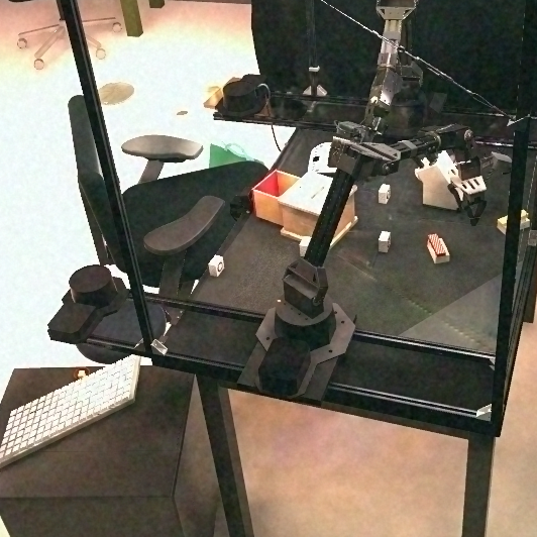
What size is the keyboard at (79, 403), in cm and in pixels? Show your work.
Actual span ≈ 36.7 cm
Edges: (2, 441), (138, 374)
Apparent span = √((138 - 2)² + (441 - 374)²) = 152 px
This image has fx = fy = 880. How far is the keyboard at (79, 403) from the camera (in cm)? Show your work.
Distance from the camera = focal length · actual span / apparent span = 880 · 36.7 / 152 = 212.5 cm
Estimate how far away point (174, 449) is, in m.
2.073
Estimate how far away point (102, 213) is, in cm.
238.9
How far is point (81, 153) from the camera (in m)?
2.410
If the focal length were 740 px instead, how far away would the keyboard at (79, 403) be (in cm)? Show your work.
Distance from the camera = focal length · actual span / apparent span = 740 · 36.7 / 152 = 178.7 cm
